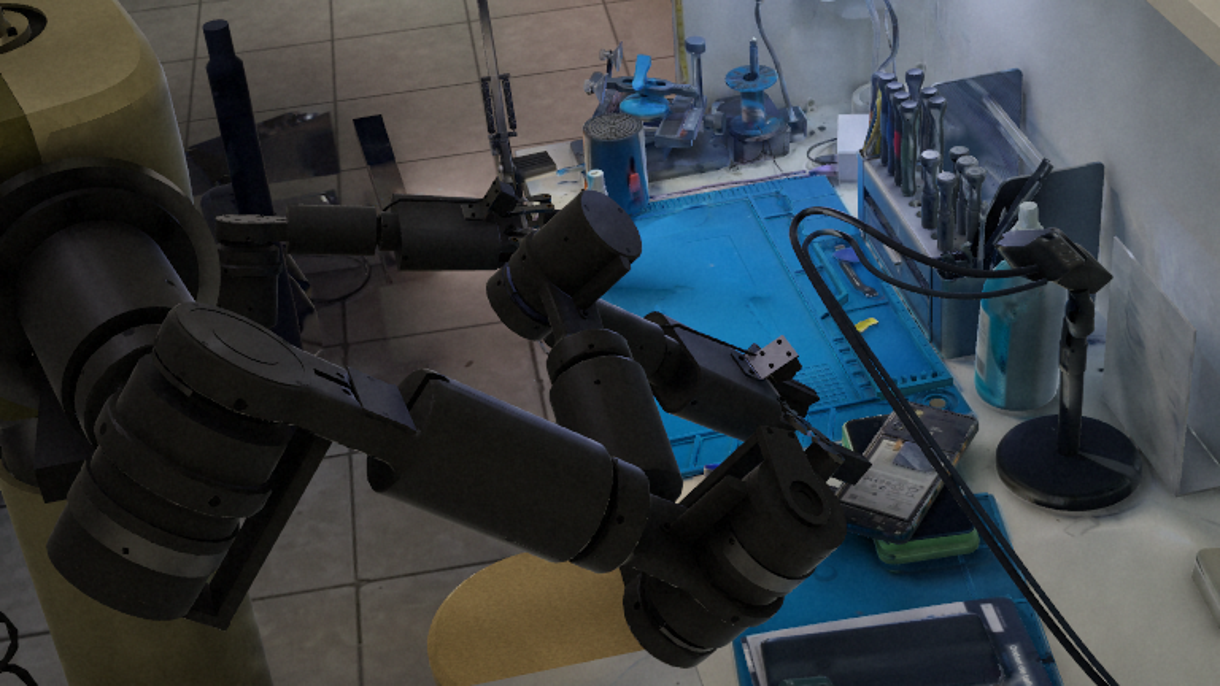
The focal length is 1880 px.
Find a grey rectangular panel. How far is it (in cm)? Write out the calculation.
Position in the image: (1147, 413)
Edge pixels: (1129, 250), (1170, 488)
Apparent size = sqrt((1170 - 1129)**2 + (488 - 250)**2) = 242 px
Physical size ~ 19.8 cm
Distance from the camera = focal length * physical size / apparent size = 1880 * 19.8 / 242 = 153.8 cm
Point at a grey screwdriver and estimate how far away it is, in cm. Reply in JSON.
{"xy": [976, 180], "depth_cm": 166.6}
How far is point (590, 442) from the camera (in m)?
1.057
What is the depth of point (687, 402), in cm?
137.5
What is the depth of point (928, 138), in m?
1.768
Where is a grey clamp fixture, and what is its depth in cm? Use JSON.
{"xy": [690, 105], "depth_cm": 204.6}
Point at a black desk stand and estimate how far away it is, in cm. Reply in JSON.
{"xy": [1025, 462], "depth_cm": 156.1}
